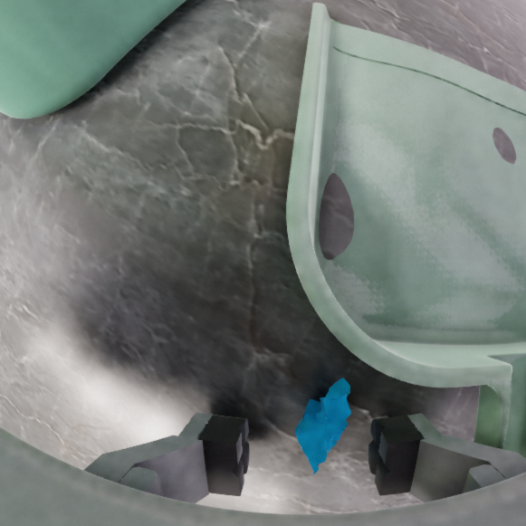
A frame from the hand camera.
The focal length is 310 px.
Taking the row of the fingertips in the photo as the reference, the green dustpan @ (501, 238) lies above it.
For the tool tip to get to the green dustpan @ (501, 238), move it 71 mm right, 60 mm up and 14 mm forward.
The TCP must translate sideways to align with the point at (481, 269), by 60 mm right.
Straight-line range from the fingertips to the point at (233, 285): 51 mm.
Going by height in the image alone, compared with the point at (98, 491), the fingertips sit higher.
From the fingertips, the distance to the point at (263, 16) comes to 152 mm.
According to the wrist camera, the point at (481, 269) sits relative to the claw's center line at 49 mm up.
